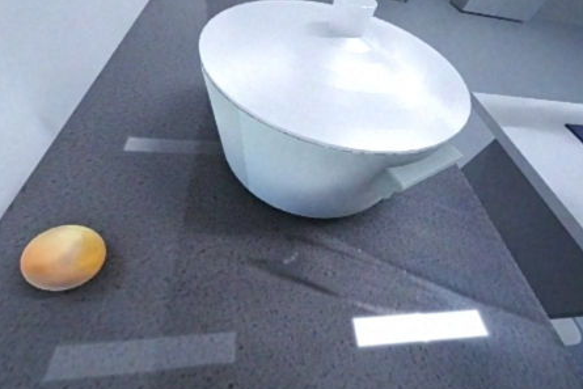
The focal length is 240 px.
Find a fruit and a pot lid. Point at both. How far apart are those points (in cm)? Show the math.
Fruit: pixel (67, 245), depth ~ 18.4 cm
Pot lid: pixel (350, 66), depth ~ 19.2 cm
Difference in the image plane ~ 25.8 cm
Depth difference = 19.2 - 18.4 = 0.8 cm
Total distance = sqrt(difference in the image plane**2 + depth difference**2) = sqrt(25.8**2 + 0.8**2) = 25.8 cm
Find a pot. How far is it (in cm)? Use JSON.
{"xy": [294, 178], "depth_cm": 20.3}
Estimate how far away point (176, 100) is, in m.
0.366
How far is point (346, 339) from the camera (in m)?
0.217
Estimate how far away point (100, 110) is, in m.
0.330
